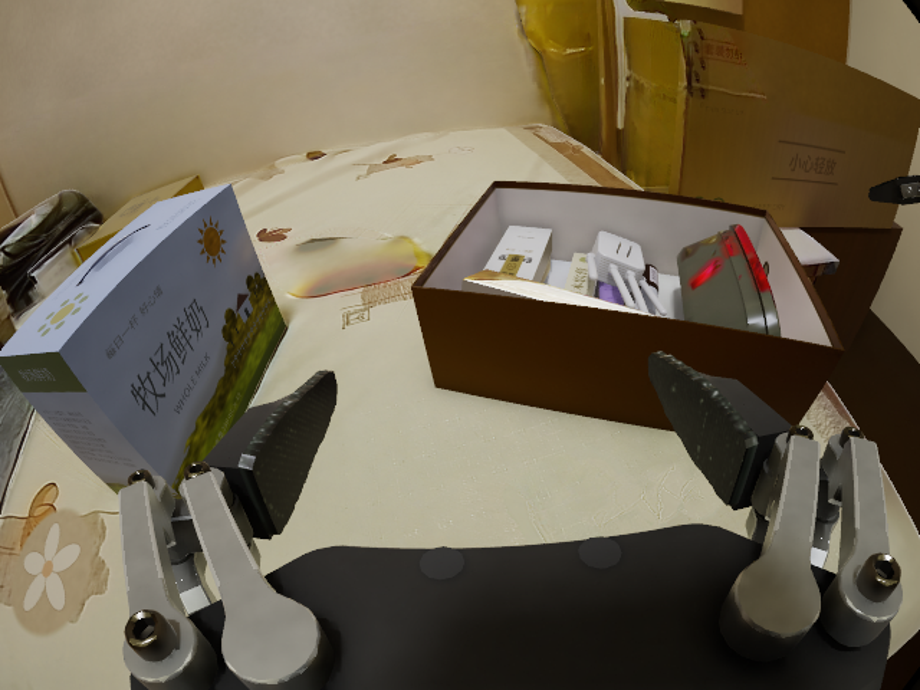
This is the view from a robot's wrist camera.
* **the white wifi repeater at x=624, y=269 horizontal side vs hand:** Right
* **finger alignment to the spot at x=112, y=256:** Left: 32.5 cm / up: 3.3 cm
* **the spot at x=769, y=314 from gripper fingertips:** 26.2 cm
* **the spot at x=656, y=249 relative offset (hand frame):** Right: 22.6 cm / up: 0.4 cm / forward: 35.6 cm
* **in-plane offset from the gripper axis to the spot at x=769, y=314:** Right: 22.7 cm / down: 1.4 cm
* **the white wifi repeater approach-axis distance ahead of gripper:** 29.2 cm
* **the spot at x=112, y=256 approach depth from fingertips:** 15.4 cm
